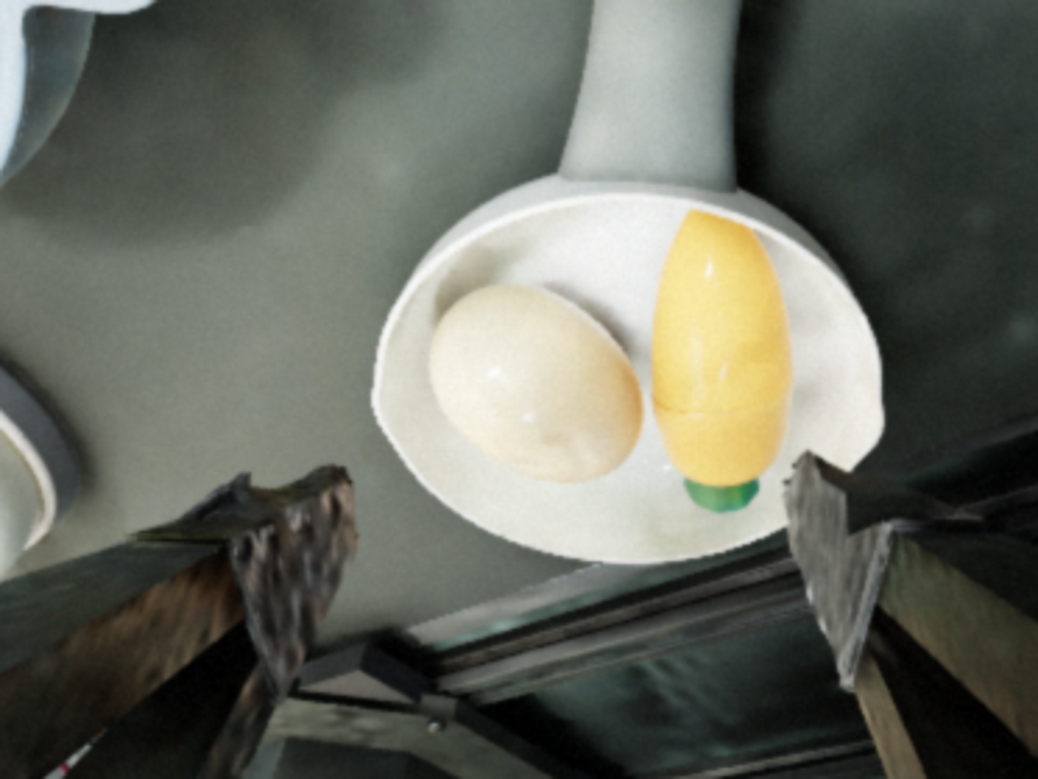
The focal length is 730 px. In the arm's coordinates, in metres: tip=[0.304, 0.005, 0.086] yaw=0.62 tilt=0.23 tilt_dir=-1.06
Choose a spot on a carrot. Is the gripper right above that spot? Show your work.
Carrot: pixel (746, 383)
Spot straight below the gripper: (594, 201)
Error right in the picture ≈ 0.034 m
Error up in the picture ≈ -0.028 m
Picture right, in the arm's axes = (cos(yaw), sin(yaw)) = (cos(0.62), sin(0.62)) = (0.814, 0.581)
Picture up, in the arm's axes = (-sin(yaw), cos(yaw)) = (-0.581, 0.814)
Move = error right × picture right + error up × picture up = 0.034 × (0.814, 0.581) + (-0.028) × (-0.581, 0.814) = (0.044, -0.003) m
New position = tip + move = (0.304, 0.005) + (0.044, -0.003) = (0.348, 0.002) m
Distance to move = √(0.044² + (-0.003)²) = 0.044 m
Lined up (within 0.02 m)? 0.044 ≥ 0.02, so no
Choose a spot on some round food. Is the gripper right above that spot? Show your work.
Round food: pixel (581, 392)
Spot straight below the gripper: (594, 201)
Error right in the picture ≈ -0.002 m
Error up in the picture ≈ -0.029 m
Picture right, in the arm's axes = (cos(yaw), sin(yaw)) = (cos(0.62), sin(0.62)) = (0.814, 0.581)
Picture up, in the arm's axes = (-sin(yaw), cos(yaw)) = (-0.581, 0.814)
Move = error right × picture right + error up × picture up = -0.002 × (0.814, 0.581) + (-0.029) × (-0.581, 0.814) = (0.015, -0.025) m
New position = tip + move = (0.304, 0.005) + (0.015, -0.025) = (0.319, -0.020) m
Distance to move = √(0.015² + (-0.025)²) = 0.029 m
Lined up (within 0.02 m)? 0.029 ≥ 0.02, so no
